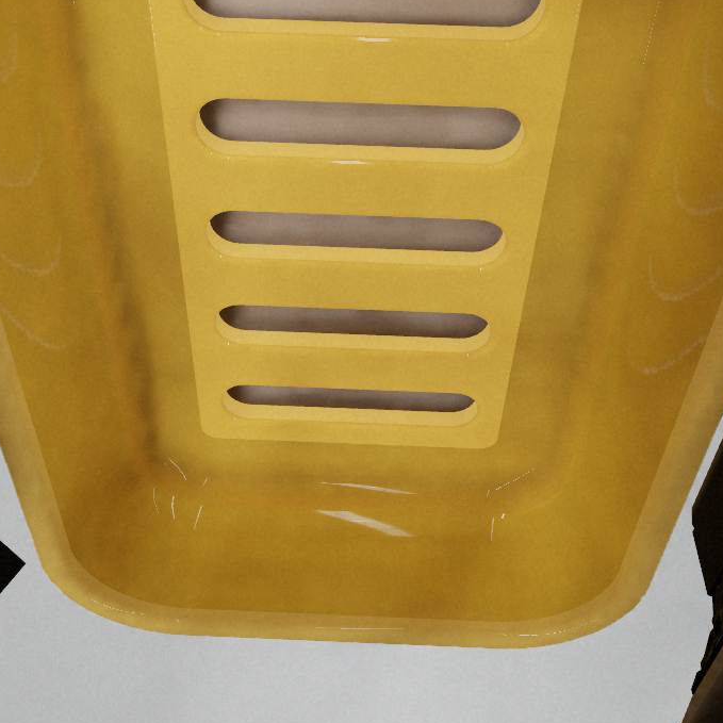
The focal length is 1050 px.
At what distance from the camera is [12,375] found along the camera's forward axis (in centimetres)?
12.8

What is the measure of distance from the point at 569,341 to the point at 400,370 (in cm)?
2.5

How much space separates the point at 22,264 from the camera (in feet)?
0.408

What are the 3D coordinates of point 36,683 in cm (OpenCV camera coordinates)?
(-11.0, 10.9, 35.6)

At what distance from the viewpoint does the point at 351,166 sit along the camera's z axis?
0.433 feet

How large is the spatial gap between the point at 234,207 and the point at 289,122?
0.51 inches

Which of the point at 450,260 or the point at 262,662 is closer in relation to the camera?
the point at 450,260

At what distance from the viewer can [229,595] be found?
0.558ft

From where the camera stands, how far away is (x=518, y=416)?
0.544ft

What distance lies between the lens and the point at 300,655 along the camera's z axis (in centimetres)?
34.8

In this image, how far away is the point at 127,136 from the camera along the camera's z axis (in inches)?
5.10

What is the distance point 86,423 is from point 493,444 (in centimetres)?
6.4

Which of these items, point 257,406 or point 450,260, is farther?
point 257,406

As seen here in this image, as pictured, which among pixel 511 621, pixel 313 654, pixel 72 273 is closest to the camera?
pixel 72 273

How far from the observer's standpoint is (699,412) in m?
0.127

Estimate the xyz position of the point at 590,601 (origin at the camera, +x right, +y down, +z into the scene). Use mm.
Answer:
(35, 37, 164)

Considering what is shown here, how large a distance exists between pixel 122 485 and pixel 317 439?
0.106 ft

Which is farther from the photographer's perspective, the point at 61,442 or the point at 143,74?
the point at 61,442

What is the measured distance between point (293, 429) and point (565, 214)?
58 millimetres

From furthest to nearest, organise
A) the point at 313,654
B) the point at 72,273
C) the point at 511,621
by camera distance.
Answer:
1. the point at 313,654
2. the point at 511,621
3. the point at 72,273

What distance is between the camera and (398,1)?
0.399ft

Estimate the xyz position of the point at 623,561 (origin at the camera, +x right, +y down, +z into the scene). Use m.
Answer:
(0.038, 0.029, 0.156)

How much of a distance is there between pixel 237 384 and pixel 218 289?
20 millimetres
